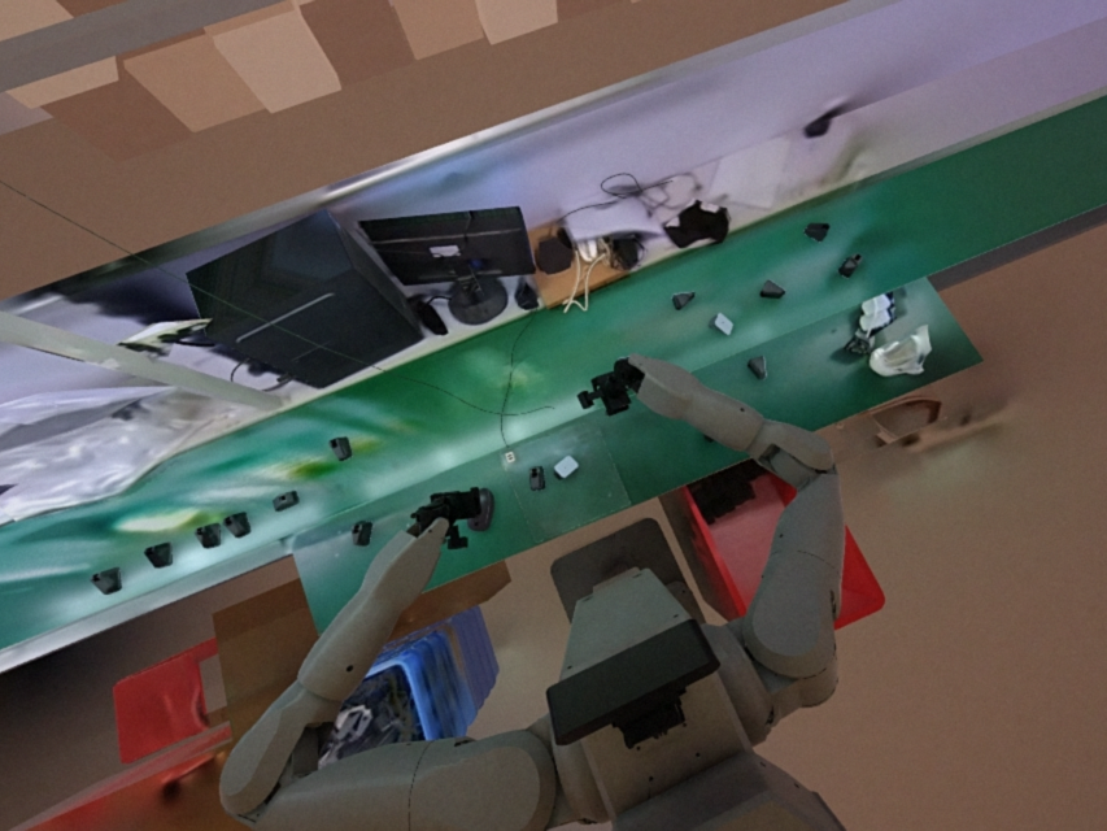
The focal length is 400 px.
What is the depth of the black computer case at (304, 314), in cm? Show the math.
Real size ≈ 42.8 cm
Opposite edges: (265, 236), (337, 380)
Apparent size = √((337 − 265)² + (380 − 236)²) = 161 px
Depth = focal length × real size ÷ apparent size = 400 × 42.8 ÷ 161 = 106.3 cm
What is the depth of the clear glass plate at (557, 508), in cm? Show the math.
Real size ≈ 30.0 cm
Opposite edges: (518, 497), (611, 458)
Apparent size = √((611 − 518)² + (497 − 458)²) = 101 px
Depth = focal length × real size ÷ apparent size = 400 × 30.0 ÷ 101 = 118.8 cm
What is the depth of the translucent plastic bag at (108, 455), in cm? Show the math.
Real size ≈ 32.6 cm
Opposite edges: (95, 389), (116, 495)
Apparent size = √((116 − 95)² + (495 − 389)²) = 108 px
Depth = focal length × real size ÷ apparent size = 400 × 32.6 ÷ 108 = 120.7 cm
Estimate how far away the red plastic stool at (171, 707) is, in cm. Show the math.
Real size ≈ 28.1 cm
Opposite edges: (153, 665), (184, 738)
Apparent size = √((184 − 153)² + (738 − 665)²) = 79 px
Depth = focal length × real size ÷ apparent size = 400 × 28.1 ÷ 79 = 142.3 cm
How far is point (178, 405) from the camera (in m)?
1.192
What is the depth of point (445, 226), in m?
1.033
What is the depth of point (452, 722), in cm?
124.5
